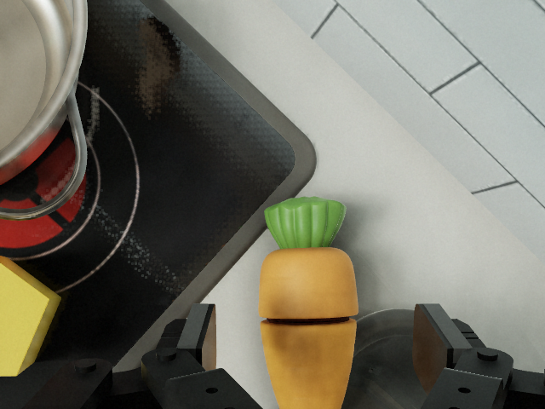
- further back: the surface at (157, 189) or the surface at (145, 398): the surface at (157, 189)
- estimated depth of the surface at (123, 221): 25.6 centimeters
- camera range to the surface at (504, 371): 15.2 centimeters
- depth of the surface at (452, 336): 17.5 centimeters
